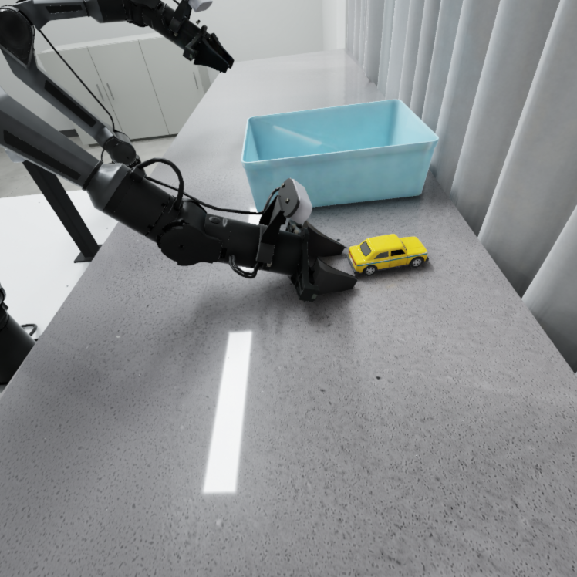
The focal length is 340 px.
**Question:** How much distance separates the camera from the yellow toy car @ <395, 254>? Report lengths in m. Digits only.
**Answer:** 0.464

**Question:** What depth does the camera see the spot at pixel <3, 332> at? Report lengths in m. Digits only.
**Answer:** 0.475

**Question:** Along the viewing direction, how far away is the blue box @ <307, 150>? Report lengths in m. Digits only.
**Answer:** 0.750

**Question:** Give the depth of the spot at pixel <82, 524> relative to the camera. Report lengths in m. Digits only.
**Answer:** 0.282

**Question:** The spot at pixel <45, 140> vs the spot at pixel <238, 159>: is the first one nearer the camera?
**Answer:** Yep.

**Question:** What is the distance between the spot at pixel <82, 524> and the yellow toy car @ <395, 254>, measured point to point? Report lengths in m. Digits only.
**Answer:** 0.441

